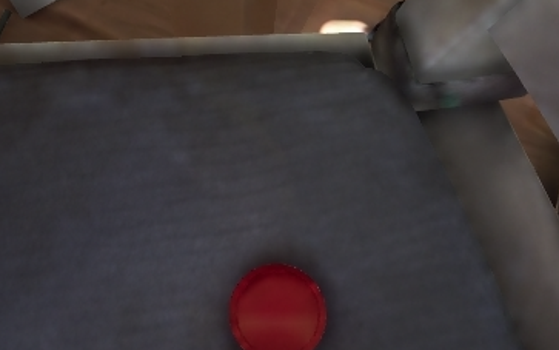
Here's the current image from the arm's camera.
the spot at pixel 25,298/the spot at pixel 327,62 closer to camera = the spot at pixel 25,298
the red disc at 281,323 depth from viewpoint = 186 millimeters
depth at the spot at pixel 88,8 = 731 millimeters
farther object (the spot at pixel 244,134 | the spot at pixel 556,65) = the spot at pixel 244,134
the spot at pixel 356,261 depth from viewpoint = 197 millimeters
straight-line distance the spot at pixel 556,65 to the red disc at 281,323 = 117 millimeters
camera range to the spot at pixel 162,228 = 191 millimeters
